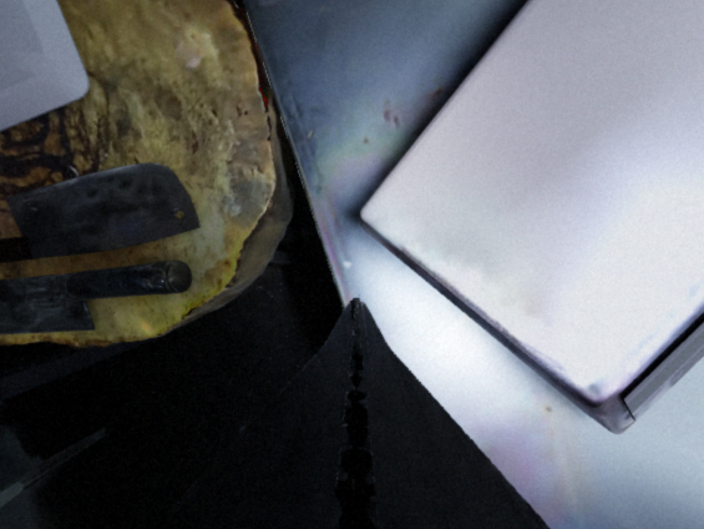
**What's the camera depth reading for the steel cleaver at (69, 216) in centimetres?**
31.4 centimeters.

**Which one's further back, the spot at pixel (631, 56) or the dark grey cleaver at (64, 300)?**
The dark grey cleaver at (64, 300).

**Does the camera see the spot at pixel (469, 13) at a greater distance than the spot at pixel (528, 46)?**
Yep.

